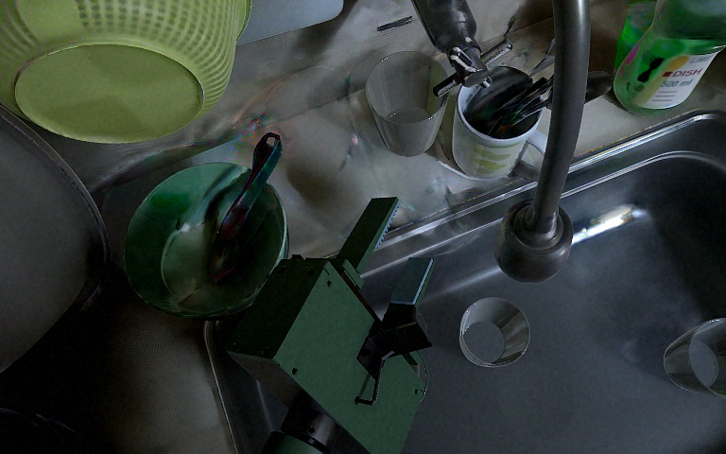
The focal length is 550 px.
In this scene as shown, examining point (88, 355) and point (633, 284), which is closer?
point (88, 355)

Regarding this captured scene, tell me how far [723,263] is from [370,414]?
0.507 metres

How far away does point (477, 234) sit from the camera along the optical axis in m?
0.597

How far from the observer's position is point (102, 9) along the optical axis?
0.913ft

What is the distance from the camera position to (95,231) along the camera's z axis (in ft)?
1.697

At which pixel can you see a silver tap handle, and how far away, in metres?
(469, 67), 0.382 metres

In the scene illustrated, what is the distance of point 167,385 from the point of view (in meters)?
0.567

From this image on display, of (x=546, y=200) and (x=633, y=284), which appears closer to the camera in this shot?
(x=546, y=200)

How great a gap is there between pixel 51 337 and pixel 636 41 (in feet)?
2.413

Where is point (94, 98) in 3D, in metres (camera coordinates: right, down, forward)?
(-0.162, -0.077, 0.333)

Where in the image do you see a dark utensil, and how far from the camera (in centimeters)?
(226, 251), 55.2 centimeters

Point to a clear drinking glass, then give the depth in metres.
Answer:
(491,340), 0.657 metres

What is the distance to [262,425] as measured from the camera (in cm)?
54.6

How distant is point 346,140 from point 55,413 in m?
0.423

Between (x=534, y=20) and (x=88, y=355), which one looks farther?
(x=534, y=20)

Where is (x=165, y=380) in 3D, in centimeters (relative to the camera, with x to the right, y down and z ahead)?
(-20.3, 15.8, 56.9)

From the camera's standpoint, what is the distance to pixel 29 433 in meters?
0.562

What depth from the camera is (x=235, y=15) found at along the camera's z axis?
0.363 m

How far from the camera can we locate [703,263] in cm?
66.5

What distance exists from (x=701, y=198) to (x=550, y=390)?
0.284 meters
